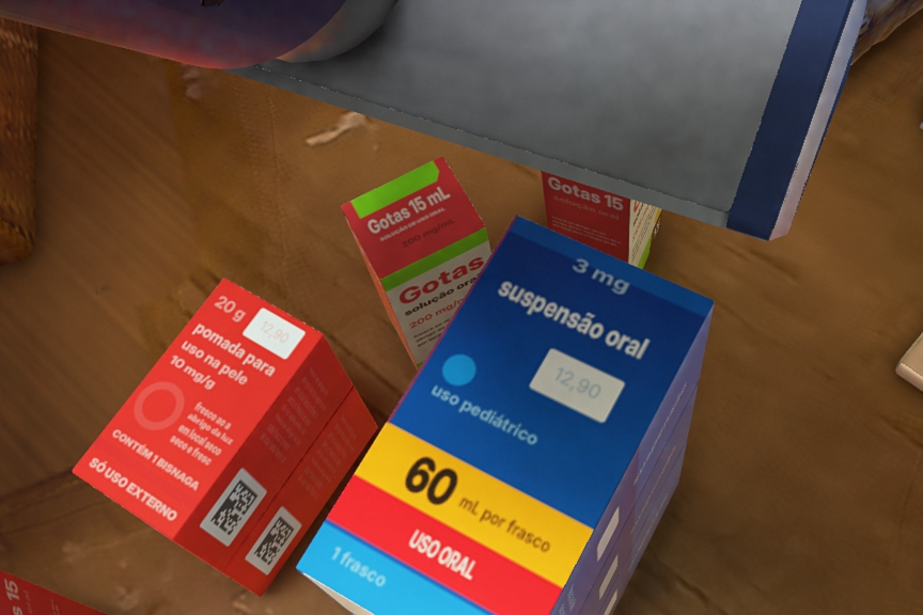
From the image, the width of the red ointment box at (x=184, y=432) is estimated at 77 mm.
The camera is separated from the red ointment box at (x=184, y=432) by 328 mm.
